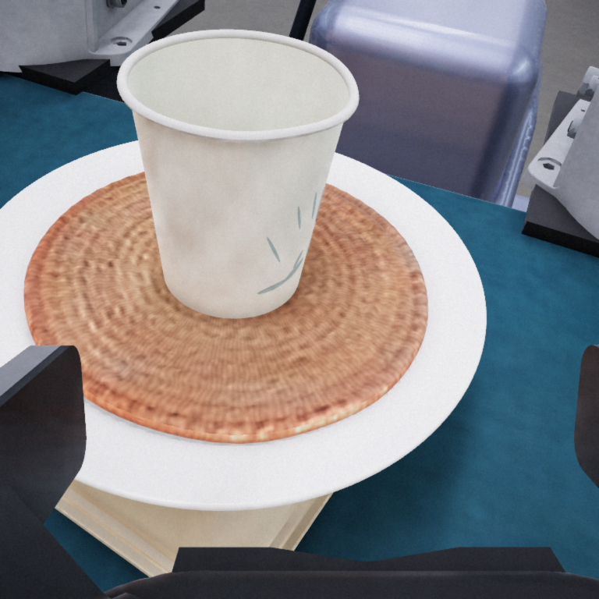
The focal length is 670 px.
Please report the distance between the lens and the white paper cup located at (218, 179). Use millimeters. Tell me briefly.
Approximately 200 millimetres.
how much to nudge the hand left or right for the white paper cup located at (218, 179)
Use millimeters. Tell me briefly.
About 29 millimetres to the left.
In this picture, the surface at (98, 565) is left of the gripper or right? Tell me briefly.
Left, I think.
